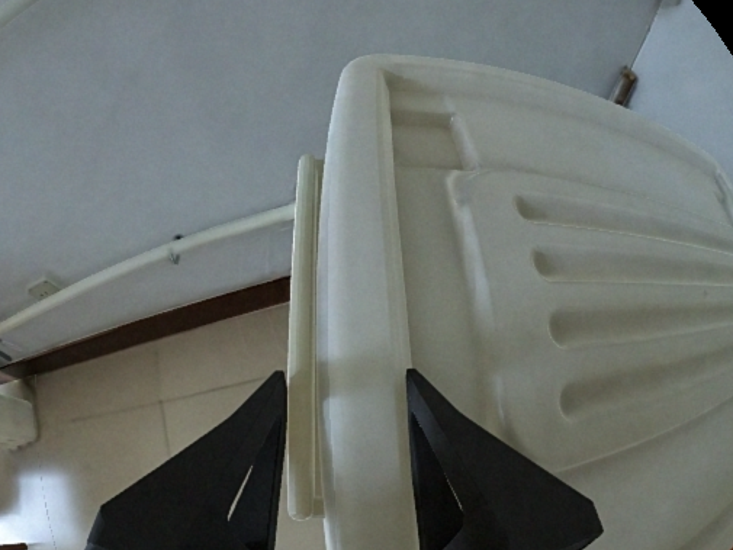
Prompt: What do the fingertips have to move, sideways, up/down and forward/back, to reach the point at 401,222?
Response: 1.0 inches right, 1.5 inches up, 2.4 inches forward

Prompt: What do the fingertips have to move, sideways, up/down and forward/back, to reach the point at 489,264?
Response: 2.4 inches right, 1.2 inches up, 1.4 inches forward

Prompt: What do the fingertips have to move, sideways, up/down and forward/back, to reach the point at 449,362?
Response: 1.6 inches right, 0.0 inches up, 0.4 inches forward

